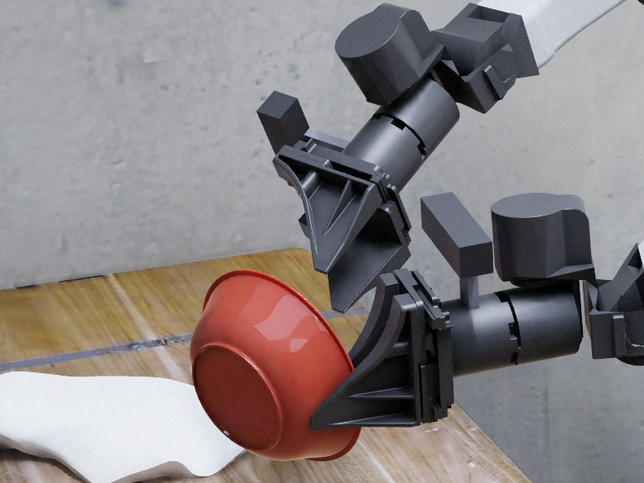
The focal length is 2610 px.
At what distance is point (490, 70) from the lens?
211.5cm

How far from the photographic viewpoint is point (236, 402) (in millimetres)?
1962

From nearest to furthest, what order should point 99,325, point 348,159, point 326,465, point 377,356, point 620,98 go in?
point 377,356, point 348,159, point 326,465, point 99,325, point 620,98

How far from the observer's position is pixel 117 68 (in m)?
2.718

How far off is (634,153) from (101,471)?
907 mm

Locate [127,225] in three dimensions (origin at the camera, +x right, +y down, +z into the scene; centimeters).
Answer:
(-20.6, -1.7, 276.9)

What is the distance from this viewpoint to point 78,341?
259.1 cm

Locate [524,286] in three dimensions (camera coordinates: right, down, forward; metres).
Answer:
(0.149, 0.033, 1.927)

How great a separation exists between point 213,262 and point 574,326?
0.918 metres

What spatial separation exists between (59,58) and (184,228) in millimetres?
233

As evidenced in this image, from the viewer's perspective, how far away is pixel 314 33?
109.11 inches

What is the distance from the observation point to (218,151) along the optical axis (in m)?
2.776

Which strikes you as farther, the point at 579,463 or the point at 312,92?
the point at 579,463

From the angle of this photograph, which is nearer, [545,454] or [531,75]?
[531,75]

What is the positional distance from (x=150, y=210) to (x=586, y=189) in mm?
499

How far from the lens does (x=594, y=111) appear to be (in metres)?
2.892

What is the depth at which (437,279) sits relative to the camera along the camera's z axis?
9.492 feet
